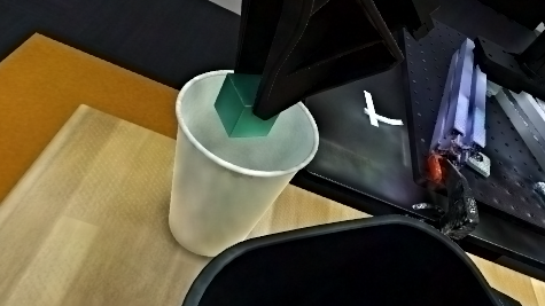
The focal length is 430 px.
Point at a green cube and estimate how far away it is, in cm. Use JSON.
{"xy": [236, 115], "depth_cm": 22.5}
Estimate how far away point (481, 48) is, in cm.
64.0
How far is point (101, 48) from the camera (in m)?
1.431
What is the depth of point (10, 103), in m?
1.148
